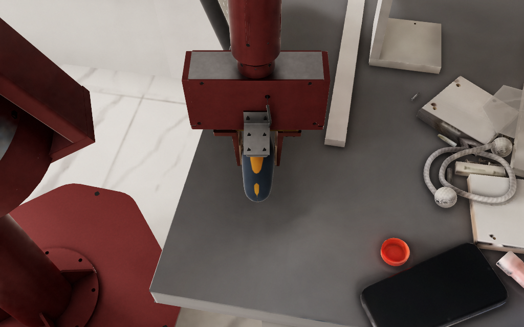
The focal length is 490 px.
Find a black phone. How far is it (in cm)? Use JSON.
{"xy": [420, 297], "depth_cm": 57.8}
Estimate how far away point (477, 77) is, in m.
0.79
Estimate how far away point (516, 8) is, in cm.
88.7
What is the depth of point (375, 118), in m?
0.75
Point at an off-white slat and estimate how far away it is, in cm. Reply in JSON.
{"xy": [337, 114], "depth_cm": 73.6}
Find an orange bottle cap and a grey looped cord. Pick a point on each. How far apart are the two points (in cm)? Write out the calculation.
Orange bottle cap: pixel (399, 250), depth ≈ 62.1 cm
Grey looped cord: pixel (445, 193), depth ≈ 63.8 cm
Gap in the image plane ≈ 9.5 cm
Depth gap = 63.8 − 62.1 = 1.7 cm
Distance = √(gap in the image plane² + depth gap²) = √(9.5² + 1.7²) = 9.7 cm
